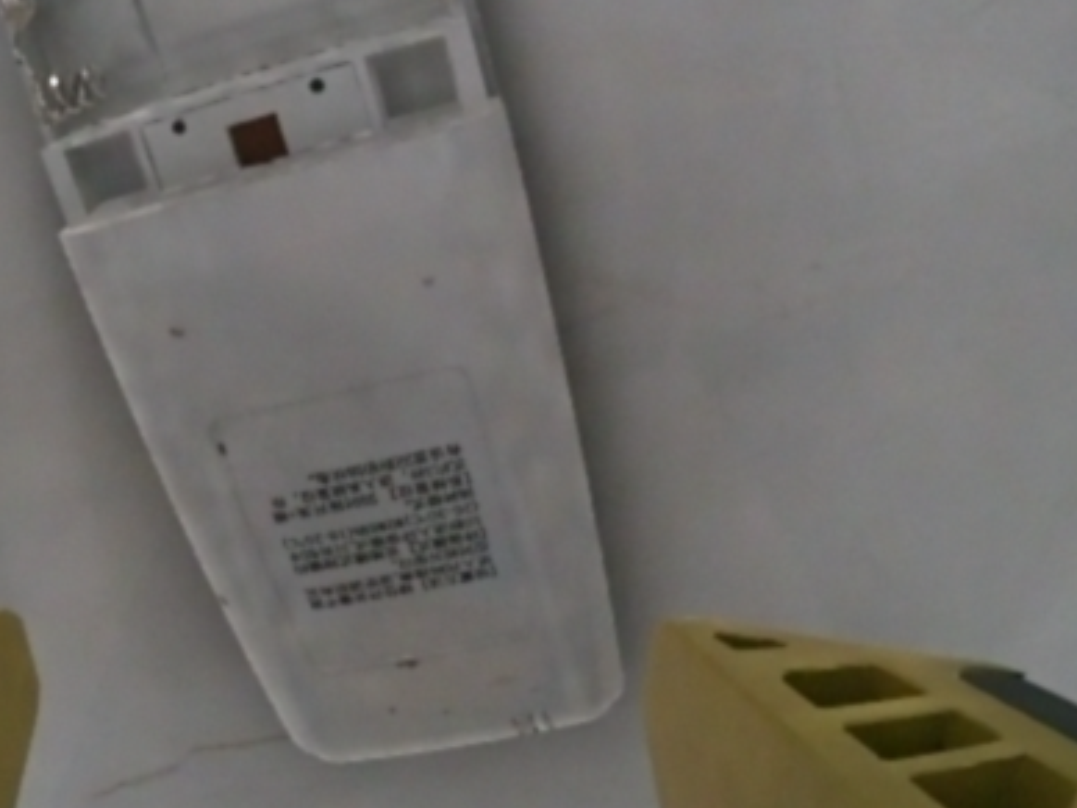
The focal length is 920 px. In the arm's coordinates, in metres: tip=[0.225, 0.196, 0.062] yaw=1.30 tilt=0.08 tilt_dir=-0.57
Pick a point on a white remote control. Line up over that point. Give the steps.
White remote control: at (229, 18)
Where the gripper would land: (343, 550)
Offset right in the image ~ -0.014 m
Offset up in the image ~ 0.065 m
Image right, in the arm's axes = (cos(yaw), sin(yaw)) = (cos(1.30), sin(1.30)) = (0.267, 0.964)
Image up, in the arm's axes = (-sin(yaw), cos(yaw)) = (-0.964, 0.267)
Move = offset right * image right + offset up * image up = -0.014 * (0.267, 0.964) + 0.065 * (-0.964, 0.267) = (-0.066, 0.004) m
Goal = tip + move = (0.225, 0.196) + (-0.066, 0.004) = (0.159, 0.200) m
Distance to move = sqrt((-0.066)**2 + 0.004**2) = 0.066 m
Lined up already (within 0.02 m)? 0.066 >= 0.02, so no
